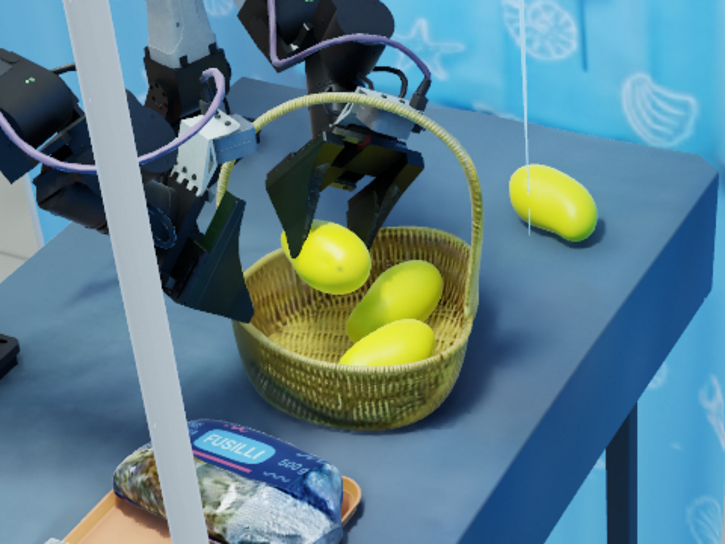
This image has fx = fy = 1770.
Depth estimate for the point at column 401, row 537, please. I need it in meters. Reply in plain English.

Relative to the camera, the point at column 401, row 537 sits at a depth of 1.50 m.

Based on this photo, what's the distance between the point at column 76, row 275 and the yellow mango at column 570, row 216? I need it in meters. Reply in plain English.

The point at column 76, row 275 and the yellow mango at column 570, row 216 are 0.52 m apart.

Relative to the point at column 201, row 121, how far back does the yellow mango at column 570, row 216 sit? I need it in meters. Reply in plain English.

The distance from the camera to the yellow mango at column 570, row 216 exceeds that to the point at column 201, row 121 by 0.47 m.

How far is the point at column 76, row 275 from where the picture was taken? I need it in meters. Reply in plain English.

The distance from the camera to the point at column 76, row 275 is 1.88 m.

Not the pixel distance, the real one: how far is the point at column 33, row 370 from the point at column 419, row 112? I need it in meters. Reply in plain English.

Between the point at column 33, row 370 and the point at column 419, row 112, the distance is 0.47 m.

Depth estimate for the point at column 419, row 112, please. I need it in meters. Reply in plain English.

The point at column 419, row 112 has a depth from the camera of 1.60 m.

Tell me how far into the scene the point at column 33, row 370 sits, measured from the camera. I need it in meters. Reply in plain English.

The camera depth at the point at column 33, row 370 is 1.74 m.

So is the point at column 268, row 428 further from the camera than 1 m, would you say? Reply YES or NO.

YES.

